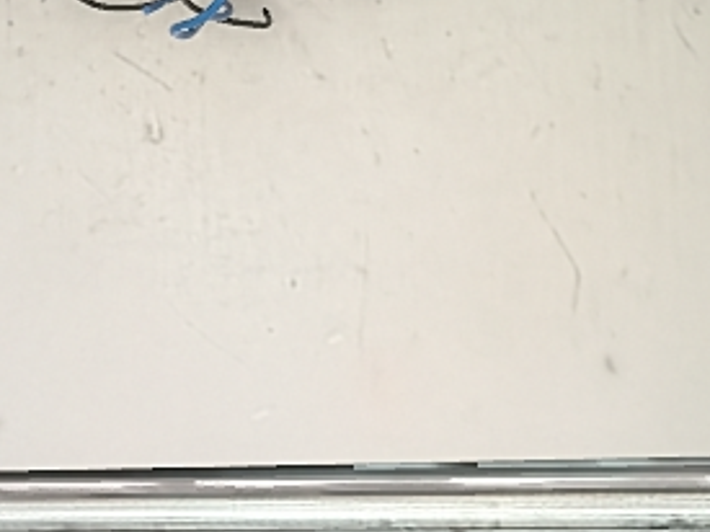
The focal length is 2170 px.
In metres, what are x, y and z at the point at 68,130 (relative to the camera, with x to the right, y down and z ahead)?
(-0.086, -0.041, 0.647)

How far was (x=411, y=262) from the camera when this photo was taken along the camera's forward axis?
0.631 m

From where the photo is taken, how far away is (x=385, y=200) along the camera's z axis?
63.1 centimetres

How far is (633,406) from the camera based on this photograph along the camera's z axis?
2.038 feet

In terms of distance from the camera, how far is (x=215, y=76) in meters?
0.638

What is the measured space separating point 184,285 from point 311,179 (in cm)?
5.0

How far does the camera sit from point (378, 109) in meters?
0.630

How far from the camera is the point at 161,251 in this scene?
25.33 inches

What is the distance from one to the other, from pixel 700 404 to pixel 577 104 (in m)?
0.092

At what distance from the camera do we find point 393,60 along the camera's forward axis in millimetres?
629

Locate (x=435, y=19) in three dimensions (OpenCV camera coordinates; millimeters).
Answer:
(23, -71, 627)

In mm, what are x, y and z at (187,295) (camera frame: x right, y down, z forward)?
(-50, 9, 643)

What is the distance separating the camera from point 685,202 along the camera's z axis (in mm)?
616

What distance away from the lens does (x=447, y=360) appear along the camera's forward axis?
0.630m

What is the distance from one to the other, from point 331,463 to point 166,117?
113 millimetres
